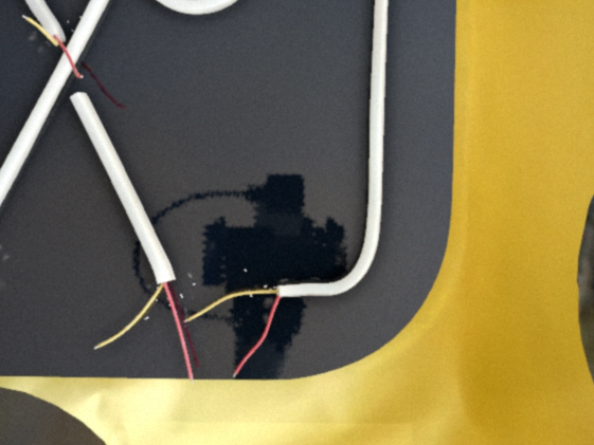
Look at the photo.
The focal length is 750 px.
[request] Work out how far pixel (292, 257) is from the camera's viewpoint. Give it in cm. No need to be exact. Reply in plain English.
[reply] From the lens, pixel (292, 257) is about 40 cm away.
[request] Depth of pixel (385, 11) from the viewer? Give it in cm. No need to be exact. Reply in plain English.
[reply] The camera is separated from pixel (385, 11) by 40 cm.
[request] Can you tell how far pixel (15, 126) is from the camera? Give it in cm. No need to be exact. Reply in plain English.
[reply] From the viewpoint of this photo, pixel (15, 126) is 40 cm away.
